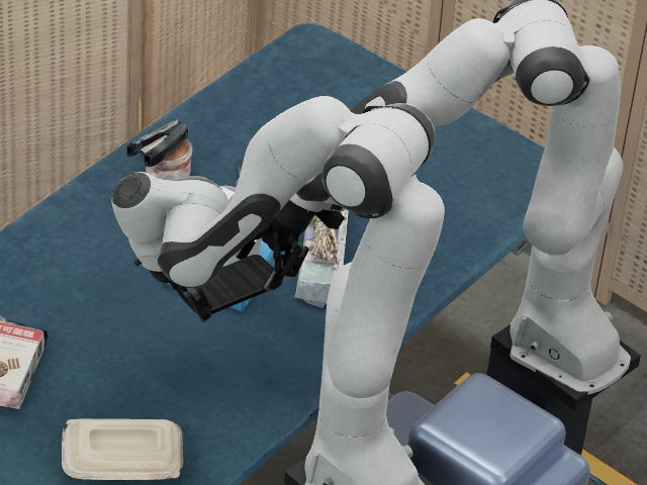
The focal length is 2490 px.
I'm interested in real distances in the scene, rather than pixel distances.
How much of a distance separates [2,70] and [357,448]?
57.37 inches

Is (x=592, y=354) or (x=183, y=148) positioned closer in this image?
(x=592, y=354)

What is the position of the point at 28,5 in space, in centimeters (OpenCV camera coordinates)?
(-59.8, -48.1, 506.1)

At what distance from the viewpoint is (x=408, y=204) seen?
373.7cm

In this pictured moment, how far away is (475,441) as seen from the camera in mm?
4229

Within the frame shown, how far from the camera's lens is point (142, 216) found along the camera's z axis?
3.975 meters

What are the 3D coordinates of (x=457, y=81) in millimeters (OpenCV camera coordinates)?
(213, -256, 3968)

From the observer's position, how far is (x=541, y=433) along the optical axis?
167.41 inches

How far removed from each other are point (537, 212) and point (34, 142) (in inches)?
60.72

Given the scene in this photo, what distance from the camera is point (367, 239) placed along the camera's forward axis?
3.799 m

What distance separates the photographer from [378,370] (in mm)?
3847

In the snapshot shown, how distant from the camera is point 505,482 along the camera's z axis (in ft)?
13.713

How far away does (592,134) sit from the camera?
4.061 metres

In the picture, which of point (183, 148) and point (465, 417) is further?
point (183, 148)

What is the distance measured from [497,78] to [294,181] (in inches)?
16.21

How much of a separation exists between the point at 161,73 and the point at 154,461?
61.86 inches

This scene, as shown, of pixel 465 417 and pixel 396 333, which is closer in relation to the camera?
pixel 396 333
